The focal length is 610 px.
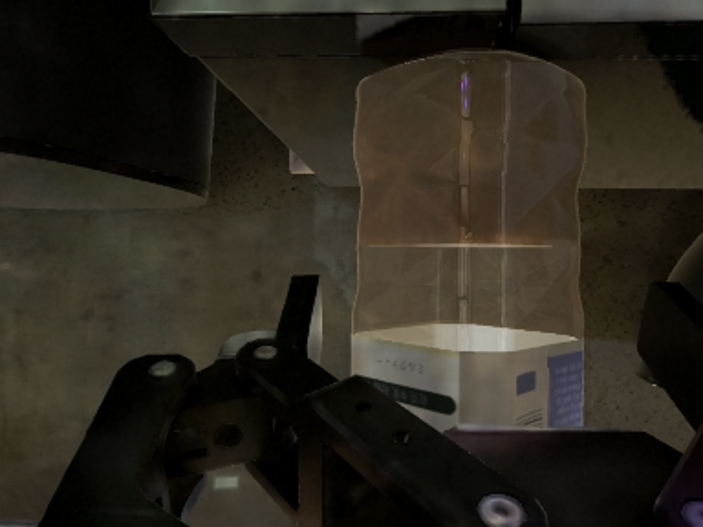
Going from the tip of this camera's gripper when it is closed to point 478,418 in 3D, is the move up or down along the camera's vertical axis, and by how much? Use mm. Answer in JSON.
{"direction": "down", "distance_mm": 31}

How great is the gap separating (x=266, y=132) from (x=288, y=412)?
46.2 cm

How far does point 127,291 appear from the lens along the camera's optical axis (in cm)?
55.1

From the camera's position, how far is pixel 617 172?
14.93 inches

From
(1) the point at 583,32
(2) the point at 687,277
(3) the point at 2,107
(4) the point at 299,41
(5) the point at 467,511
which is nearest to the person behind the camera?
(5) the point at 467,511

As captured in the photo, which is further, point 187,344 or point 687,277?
point 187,344

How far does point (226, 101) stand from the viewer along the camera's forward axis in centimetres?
54.1

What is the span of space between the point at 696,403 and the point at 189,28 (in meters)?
0.153

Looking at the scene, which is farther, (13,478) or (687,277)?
(13,478)

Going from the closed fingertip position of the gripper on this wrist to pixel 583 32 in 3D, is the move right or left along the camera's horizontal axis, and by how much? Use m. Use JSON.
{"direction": "right", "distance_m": 0.022}

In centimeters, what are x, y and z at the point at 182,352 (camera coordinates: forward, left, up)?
(54.6, 15.1, -7.9)

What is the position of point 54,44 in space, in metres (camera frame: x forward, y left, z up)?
(0.296, 0.143, 0.105)

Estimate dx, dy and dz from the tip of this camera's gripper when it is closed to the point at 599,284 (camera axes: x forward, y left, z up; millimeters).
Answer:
(338, -175, -10)

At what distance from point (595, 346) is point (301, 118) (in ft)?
1.205

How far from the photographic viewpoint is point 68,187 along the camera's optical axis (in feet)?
1.288

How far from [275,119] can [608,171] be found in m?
0.222

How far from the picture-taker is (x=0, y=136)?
28.1 centimetres

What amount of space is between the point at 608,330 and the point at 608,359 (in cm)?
2.5

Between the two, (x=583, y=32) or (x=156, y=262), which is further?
(x=156, y=262)

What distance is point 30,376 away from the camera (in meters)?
0.560

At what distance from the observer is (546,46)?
158 millimetres

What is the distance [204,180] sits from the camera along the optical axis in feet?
1.374

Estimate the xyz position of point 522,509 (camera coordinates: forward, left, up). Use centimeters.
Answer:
(7.5, -2.1, -3.1)

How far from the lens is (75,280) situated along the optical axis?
0.555m

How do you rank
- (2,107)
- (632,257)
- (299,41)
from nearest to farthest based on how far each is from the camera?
1. (299,41)
2. (2,107)
3. (632,257)

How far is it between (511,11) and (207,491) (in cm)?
49.3

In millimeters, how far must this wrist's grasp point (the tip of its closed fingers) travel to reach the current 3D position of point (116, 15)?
262
